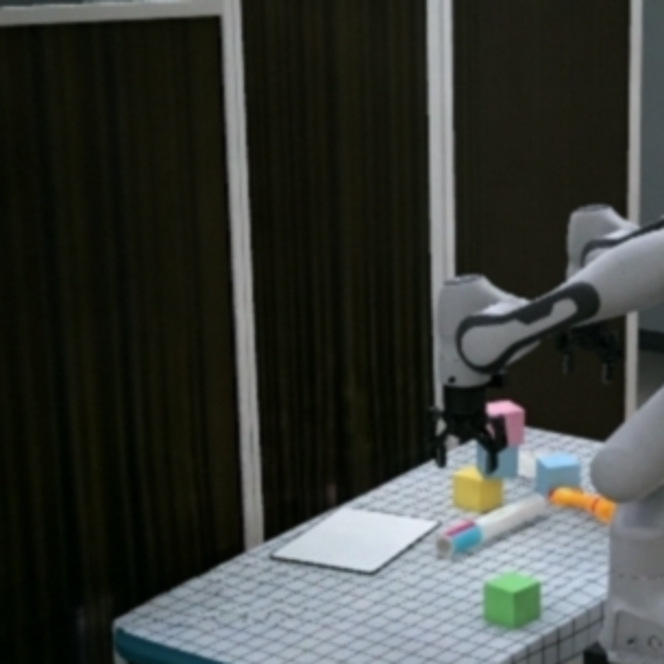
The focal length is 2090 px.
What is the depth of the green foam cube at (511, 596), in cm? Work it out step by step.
True size ≈ 10.3 cm
Endpoints: (511, 573), (511, 629)
Size in the image = 629 - 573 = 56 px
Depth = focal length × true size / size in the image = 2090 × 10.3 / 56 = 384.4 cm
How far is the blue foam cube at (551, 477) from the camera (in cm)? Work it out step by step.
True size ≈ 9.5 cm
Endpoints: (535, 477), (581, 477)
Size in the image = 581 - 535 = 46 px
Depth = focal length × true size / size in the image = 2090 × 9.5 / 46 = 431.6 cm
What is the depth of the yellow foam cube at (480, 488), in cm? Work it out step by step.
True size ≈ 10.1 cm
Endpoints: (452, 488), (502, 488)
Size in the image = 502 - 452 = 50 px
Depth = focal length × true size / size in the image = 2090 × 10.1 / 50 = 422.2 cm
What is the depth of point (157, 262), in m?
3.94
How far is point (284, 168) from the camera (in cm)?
455.3
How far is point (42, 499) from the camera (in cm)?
396.7
